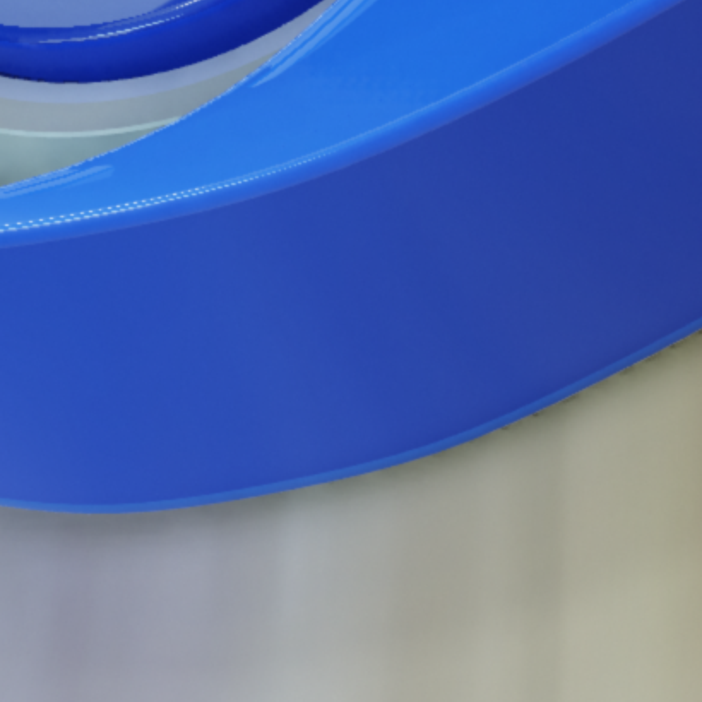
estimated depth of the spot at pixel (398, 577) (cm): 31.3
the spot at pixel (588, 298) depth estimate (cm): 30.3
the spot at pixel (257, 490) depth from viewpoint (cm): 32.1
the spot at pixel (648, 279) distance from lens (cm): 30.5
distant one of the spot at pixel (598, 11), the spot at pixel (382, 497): spot at pixel (382, 497)
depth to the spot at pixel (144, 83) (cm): 30.6
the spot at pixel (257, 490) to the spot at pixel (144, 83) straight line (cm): 5.0
